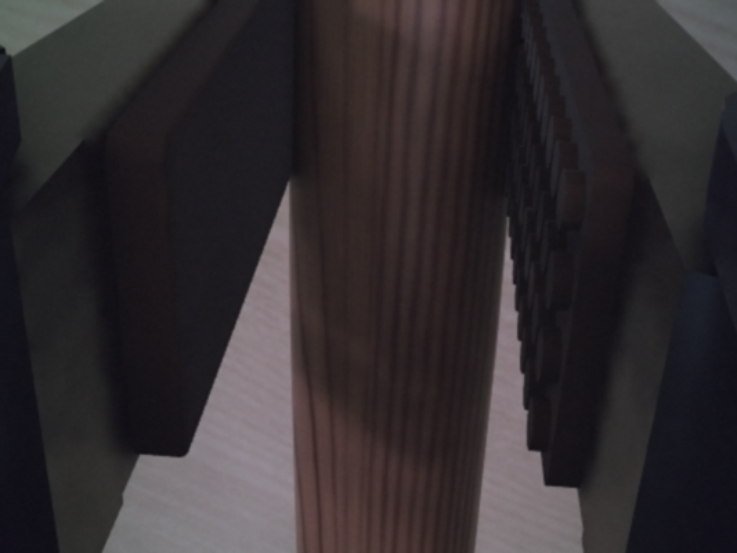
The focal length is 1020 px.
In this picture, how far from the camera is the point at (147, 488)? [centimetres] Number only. 23.8
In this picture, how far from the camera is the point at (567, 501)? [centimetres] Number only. 23.0
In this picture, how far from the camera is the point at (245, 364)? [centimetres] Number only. 23.5
